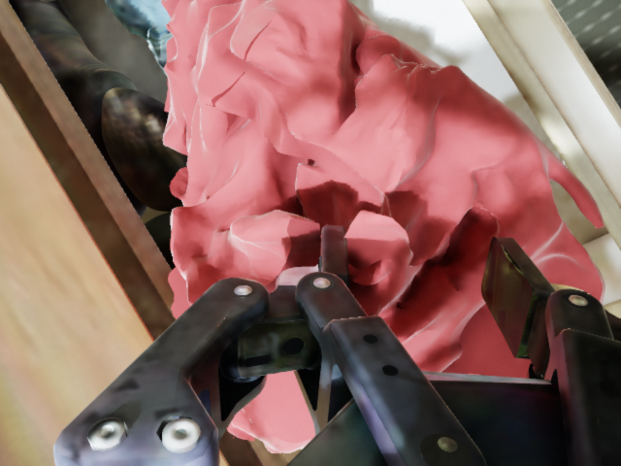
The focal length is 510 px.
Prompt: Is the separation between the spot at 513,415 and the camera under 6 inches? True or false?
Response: True.

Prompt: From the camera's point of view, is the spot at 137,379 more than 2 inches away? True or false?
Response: True.

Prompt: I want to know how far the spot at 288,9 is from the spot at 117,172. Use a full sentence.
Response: The Euclidean distance from the spot at 288,9 to the spot at 117,172 measures 14.6 inches.

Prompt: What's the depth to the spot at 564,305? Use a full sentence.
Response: The z-distance from the camera to the spot at 564,305 is 4.7 inches.

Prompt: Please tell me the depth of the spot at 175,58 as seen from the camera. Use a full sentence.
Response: The distance between the lens and the spot at 175,58 is 10.3 inches.

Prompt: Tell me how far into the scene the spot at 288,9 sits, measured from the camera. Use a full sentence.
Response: The distance between the camera and the spot at 288,9 comes out to 7.6 inches.

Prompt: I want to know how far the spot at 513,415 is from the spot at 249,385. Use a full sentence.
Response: The distance separating the spot at 513,415 and the spot at 249,385 is roughly 2.4 inches.

